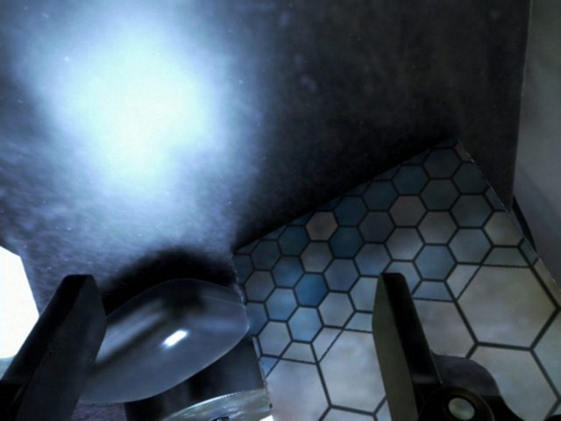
Could you tell me how far apart the spot at pixel 455,418 and the spot at pixel 255,384 really are? No need to be exact.

distance from the spot at pixel 455,418 to the spot at pixel 255,384 is roughly 9 inches

Along the viewing direction, how far away is the spot at pixel 454,286? No need to be exact.

The estimated depth of the spot at pixel 454,286 from the camera is 6 inches.

depth of the spot at pixel 450,353
No need to be exact.

The camera is separated from the spot at pixel 450,353 by 6 inches.

